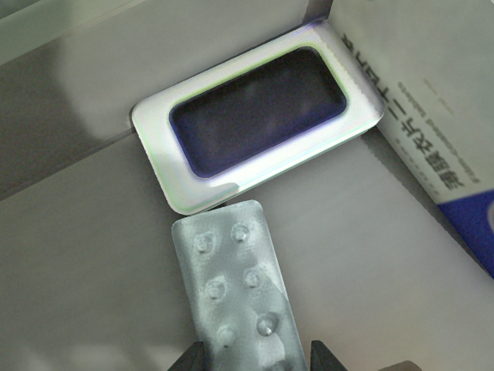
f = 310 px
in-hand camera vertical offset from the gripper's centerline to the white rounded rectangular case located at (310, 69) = up by 0.093 metres
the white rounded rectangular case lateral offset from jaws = right by 0.022 metres
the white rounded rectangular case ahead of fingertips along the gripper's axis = 0.057 metres
